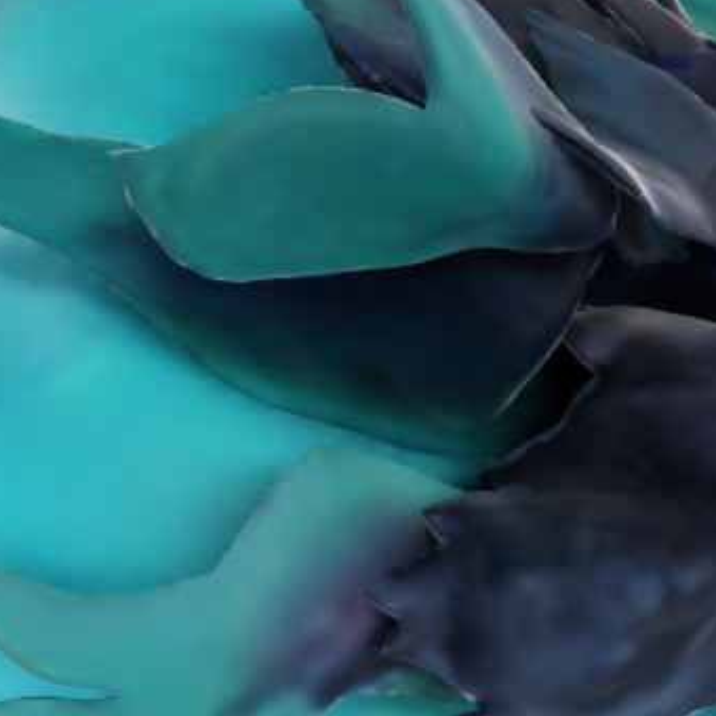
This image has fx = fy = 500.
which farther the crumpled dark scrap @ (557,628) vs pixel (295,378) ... pixel (295,378)
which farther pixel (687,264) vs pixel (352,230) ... pixel (687,264)
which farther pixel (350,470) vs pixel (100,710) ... pixel (350,470)
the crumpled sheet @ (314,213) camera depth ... 2.9 inches
